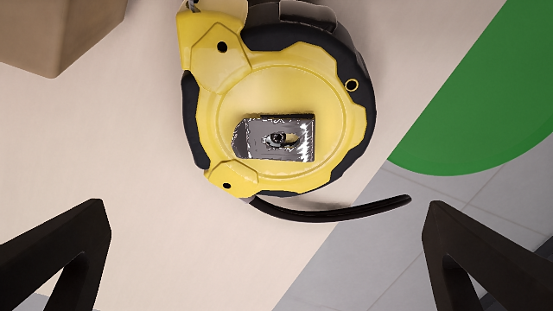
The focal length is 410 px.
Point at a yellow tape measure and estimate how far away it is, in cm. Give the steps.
Position in the image: (275, 67)
Endpoints: (186, 139), (370, 77)
Apparent size = sqrt((370 - 186)^2 + (139 - 77)^2) = 194 px
Physical size: about 8.5 cm
Distance = focal length * physical size / apparent size = 410 * 8.5 / 194 = 18.0 cm
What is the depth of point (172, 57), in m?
0.207
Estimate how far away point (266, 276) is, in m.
0.295
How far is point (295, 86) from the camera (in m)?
0.169
